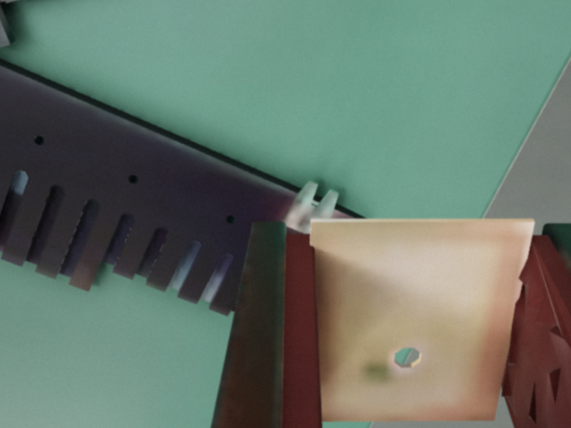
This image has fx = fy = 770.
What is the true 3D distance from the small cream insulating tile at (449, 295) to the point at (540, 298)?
10 millimetres
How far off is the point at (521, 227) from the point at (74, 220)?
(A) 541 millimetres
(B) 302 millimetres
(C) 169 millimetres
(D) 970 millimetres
C
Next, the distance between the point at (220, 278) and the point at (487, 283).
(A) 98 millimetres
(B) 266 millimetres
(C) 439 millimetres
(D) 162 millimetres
D
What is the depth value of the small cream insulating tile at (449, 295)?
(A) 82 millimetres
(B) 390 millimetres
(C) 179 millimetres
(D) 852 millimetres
A
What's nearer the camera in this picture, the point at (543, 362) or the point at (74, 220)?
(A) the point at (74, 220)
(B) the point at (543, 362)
B
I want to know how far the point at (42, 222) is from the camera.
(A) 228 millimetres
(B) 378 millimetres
A
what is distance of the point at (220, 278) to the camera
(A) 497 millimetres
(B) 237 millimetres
B
